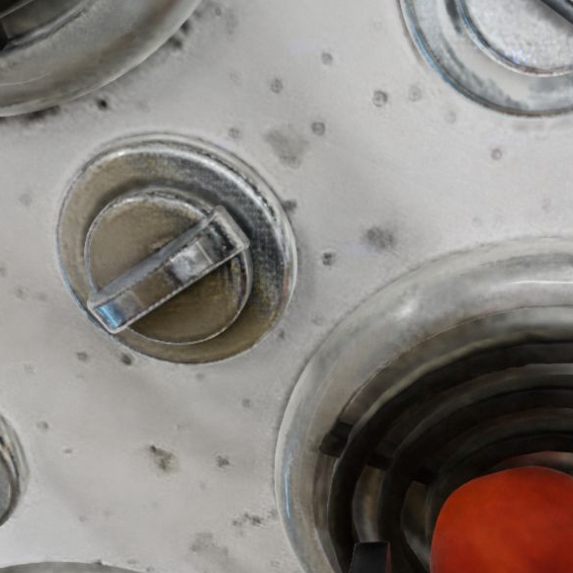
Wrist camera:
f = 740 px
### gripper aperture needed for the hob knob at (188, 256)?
35 millimetres.

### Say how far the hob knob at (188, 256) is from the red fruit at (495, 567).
86 millimetres.

